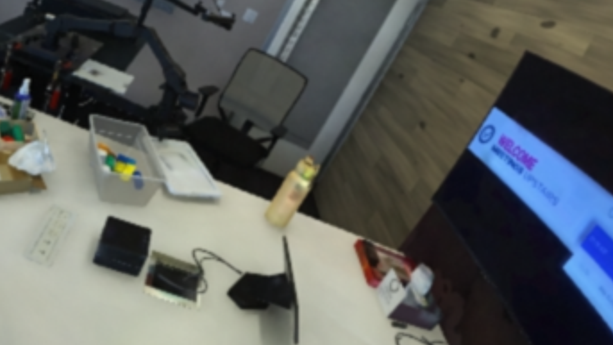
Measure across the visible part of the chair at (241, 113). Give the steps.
Real span ≈ 57.5 cm
Opposite edges: (206, 86), (276, 140)
Apparent span = √((276 − 206)² + (140 − 86)²) = 88 px
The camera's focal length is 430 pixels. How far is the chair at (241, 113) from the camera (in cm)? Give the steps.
Depth = focal length × real span ÷ apparent span = 430 × 57.5 ÷ 88 = 281.0 cm
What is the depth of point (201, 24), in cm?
315.6
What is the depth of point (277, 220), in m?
1.496
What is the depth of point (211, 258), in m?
1.186
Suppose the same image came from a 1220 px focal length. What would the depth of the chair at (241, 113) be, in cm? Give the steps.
Depth = focal length × real span ÷ apparent span = 1220 × 57.5 ÷ 88 = 797.2 cm
